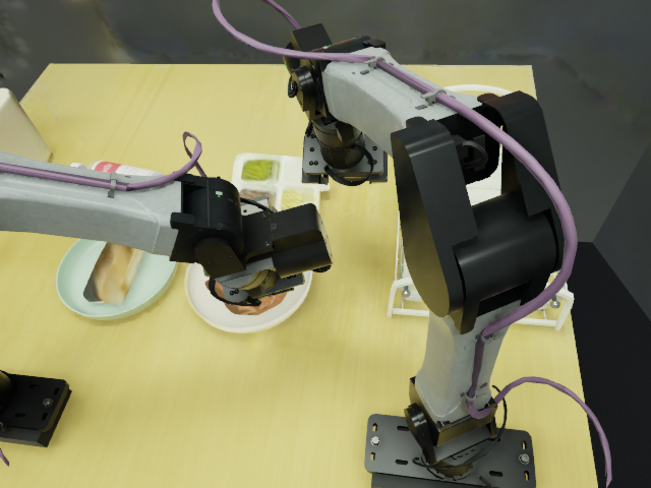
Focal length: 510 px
**Question:** Check whether the distance from the camera to the white dish rack at (407, 286) exceeds 40 inches.
Options: No | Yes
**Answer:** No

**Question:** i need the depth for pixel (257, 329)
Options: 16.7 inches | 9.3 inches | 5.2 inches | 29.9 inches
**Answer:** 29.9 inches

**Question:** What's the camera's distance to pixel (421, 101)?
Options: 22.1 inches | 13.5 inches
**Answer:** 13.5 inches

**Question:** What distance is the brown rectangular block at (122, 266) from the camera at?
Options: 32.9 inches | 70.8 inches
**Answer:** 32.9 inches

**Question:** Compute the norm of the vector from the white dish rack at (407, 286) to the brown rectangular block at (122, 266).
Options: 32.8 inches | 18.4 inches
**Answer:** 18.4 inches

**Question:** What distance separates pixel (205, 186) from the camera?
Options: 7.7 inches | 4.9 inches | 18.9 inches | 12.1 inches
**Answer:** 18.9 inches

**Question:** Measure how far pixel (205, 186) and pixel (346, 96) are from each other.
Options: 2.0 inches | 6.2 inches | 3.5 inches
**Answer:** 6.2 inches

**Question:** Compute the depth of pixel (429, 320) in camera coordinates.
Options: 29.0 inches | 16.9 inches
**Answer:** 16.9 inches

